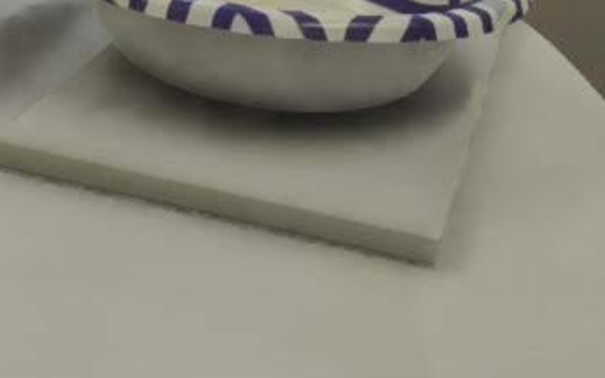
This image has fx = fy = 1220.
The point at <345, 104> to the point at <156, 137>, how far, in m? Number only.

0.054

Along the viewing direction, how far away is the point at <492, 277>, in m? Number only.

0.294

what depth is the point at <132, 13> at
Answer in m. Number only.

0.328

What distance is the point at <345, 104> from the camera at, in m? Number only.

0.338

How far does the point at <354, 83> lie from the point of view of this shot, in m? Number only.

0.331

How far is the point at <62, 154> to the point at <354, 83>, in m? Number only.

0.081

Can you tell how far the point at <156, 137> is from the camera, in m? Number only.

0.319

